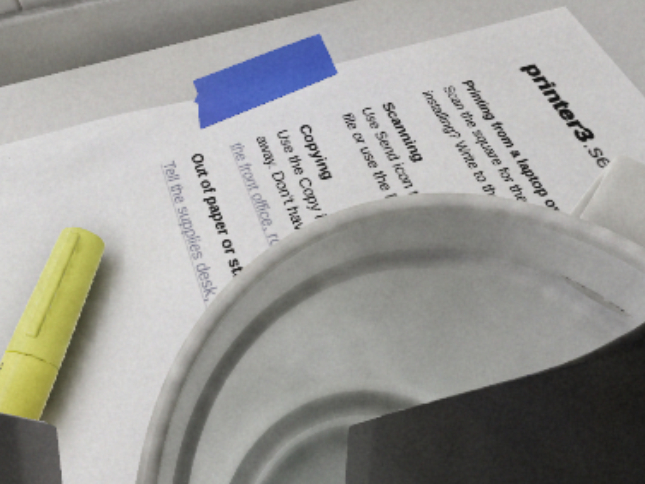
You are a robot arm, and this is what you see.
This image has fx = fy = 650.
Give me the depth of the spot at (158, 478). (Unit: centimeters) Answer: 8
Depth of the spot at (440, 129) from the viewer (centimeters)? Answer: 26
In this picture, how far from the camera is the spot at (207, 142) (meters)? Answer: 0.24
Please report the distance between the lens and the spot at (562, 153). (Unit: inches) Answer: 10
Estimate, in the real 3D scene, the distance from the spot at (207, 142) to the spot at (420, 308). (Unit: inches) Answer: 5
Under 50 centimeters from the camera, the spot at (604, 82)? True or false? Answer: true
